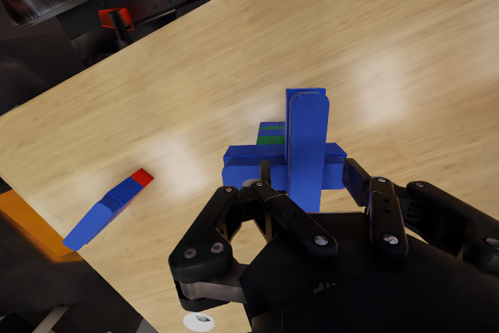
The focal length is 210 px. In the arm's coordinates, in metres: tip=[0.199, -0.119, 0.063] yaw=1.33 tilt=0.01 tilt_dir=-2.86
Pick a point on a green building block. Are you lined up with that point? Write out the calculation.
Green building block: at (266, 139)
Spot straight below the gripper: (302, 160)
Gap right in the picture: about -0.034 m
Gap up in the picture: about -0.001 m
Picture right, in the arm's axes = (cos(yaw), sin(yaw)) = (cos(1.33), sin(1.33)) = (0.238, 0.971)
Picture up, in the arm's axes = (-sin(yaw), cos(yaw)) = (-0.971, 0.238)
Move = gap right * picture right + gap up * picture up = -0.034 * (0.238, 0.971) + (-0.001) * (-0.971, 0.238) = (-0.007, -0.033) m
Target = tip + move = (0.199, -0.119) + (-0.007, -0.033) = (0.192, -0.152) m
Length of the move = sqrt((-0.007)^2 + (-0.033)^2) = 0.034 m
Lined up (within 0.02 m)? 0.034 >= 0.02, so no
